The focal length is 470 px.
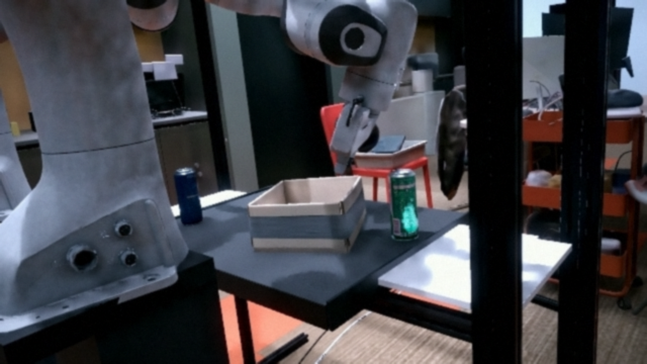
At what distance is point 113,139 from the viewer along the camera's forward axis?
1.505ft

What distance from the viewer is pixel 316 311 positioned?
709 millimetres

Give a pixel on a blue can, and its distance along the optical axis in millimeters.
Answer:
(191, 215), 1141 millimeters

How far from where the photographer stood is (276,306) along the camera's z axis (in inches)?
30.42

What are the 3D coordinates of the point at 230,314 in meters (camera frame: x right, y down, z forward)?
(-0.421, 0.605, 2.152)

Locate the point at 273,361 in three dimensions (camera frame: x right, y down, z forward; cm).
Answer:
(-18.5, 66.4, 175.0)

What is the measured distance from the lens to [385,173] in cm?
262.9

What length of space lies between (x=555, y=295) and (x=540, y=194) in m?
0.452

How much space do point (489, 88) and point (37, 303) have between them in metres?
0.539

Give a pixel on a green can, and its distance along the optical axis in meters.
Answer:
[399, 229], 0.908 meters

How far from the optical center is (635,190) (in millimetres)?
1754

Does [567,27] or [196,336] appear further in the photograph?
[567,27]

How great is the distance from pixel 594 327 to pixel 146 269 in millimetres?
793

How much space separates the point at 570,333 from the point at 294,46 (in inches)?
28.68

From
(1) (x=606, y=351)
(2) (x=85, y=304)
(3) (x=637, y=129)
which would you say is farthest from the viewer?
(3) (x=637, y=129)

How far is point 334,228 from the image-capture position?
87.1 cm

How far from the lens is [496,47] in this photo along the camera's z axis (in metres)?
0.571

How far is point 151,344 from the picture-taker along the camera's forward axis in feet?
1.603

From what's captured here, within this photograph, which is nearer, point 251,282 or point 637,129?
point 251,282
